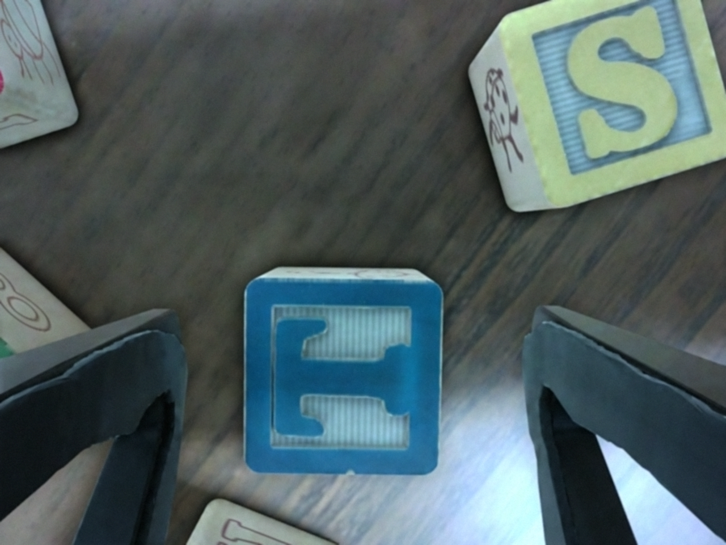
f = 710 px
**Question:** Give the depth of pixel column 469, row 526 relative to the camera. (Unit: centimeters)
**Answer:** 14

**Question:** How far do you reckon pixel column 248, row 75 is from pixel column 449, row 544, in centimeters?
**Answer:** 10

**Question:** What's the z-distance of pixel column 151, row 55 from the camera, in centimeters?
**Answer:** 14

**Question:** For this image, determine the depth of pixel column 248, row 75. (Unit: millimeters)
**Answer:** 136

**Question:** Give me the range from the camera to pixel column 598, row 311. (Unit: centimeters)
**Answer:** 14

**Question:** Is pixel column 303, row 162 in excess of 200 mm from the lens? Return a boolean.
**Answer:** false

